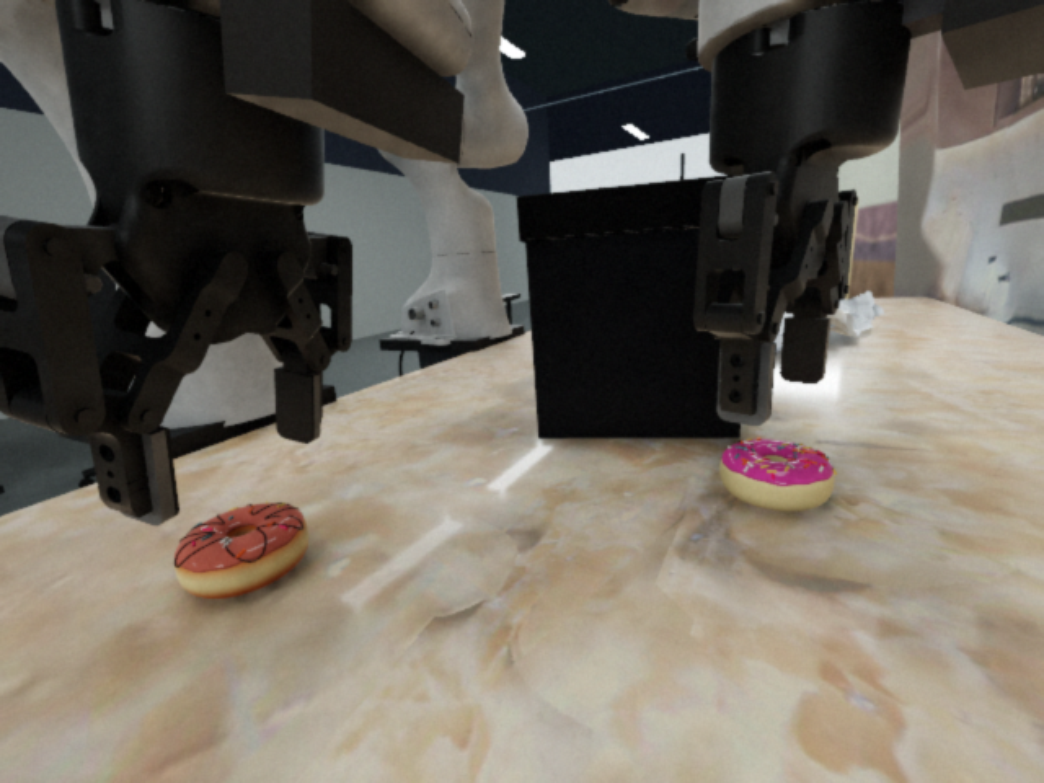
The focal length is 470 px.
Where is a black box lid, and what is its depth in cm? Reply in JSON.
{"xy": [669, 212], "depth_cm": 30.2}
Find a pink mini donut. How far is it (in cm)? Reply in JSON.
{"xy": [788, 482], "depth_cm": 23.4}
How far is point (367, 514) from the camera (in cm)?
27.2
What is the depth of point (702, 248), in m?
0.191
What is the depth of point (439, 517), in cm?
26.2
